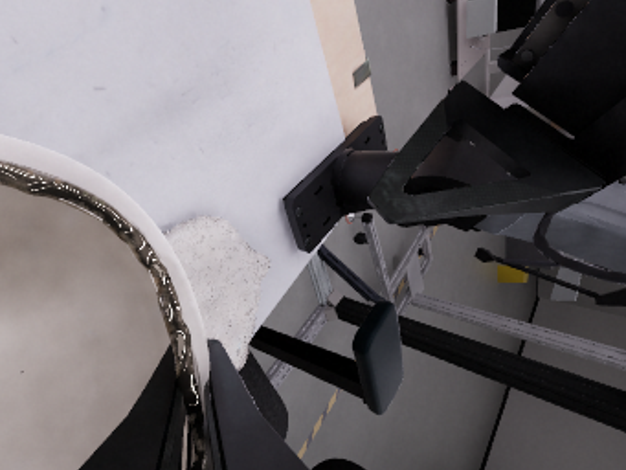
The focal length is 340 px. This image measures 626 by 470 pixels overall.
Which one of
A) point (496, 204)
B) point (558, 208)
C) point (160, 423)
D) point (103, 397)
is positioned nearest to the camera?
point (160, 423)

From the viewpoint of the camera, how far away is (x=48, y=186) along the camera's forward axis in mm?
48

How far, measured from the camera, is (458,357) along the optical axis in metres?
1.487

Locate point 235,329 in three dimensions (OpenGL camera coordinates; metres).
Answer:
(-0.075, -0.079, -0.284)

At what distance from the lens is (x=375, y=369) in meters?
0.504

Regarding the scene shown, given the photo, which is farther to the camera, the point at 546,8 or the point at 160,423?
the point at 546,8

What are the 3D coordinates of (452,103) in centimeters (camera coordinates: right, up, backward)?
(5.2, 5.9, -17.6)

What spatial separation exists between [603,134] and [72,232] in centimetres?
19.5

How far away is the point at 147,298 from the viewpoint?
0.361 feet

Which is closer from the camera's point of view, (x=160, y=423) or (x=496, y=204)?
(x=160, y=423)

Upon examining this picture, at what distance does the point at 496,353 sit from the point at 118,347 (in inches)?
59.93

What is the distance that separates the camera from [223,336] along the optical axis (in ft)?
0.901

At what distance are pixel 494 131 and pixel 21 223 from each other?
0.632 feet

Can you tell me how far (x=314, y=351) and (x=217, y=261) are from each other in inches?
15.97

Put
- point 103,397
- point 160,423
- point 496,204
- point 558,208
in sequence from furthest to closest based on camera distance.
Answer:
point 558,208 > point 496,204 > point 103,397 > point 160,423

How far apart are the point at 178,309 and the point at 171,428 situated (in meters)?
0.021

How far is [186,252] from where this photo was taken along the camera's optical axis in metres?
0.233

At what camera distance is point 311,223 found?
1.220 feet

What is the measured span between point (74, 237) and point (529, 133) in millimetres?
187

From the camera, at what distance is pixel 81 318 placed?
0.112m

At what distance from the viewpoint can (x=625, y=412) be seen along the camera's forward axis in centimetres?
128.6

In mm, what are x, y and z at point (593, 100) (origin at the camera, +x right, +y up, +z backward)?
(91, 50, -161)
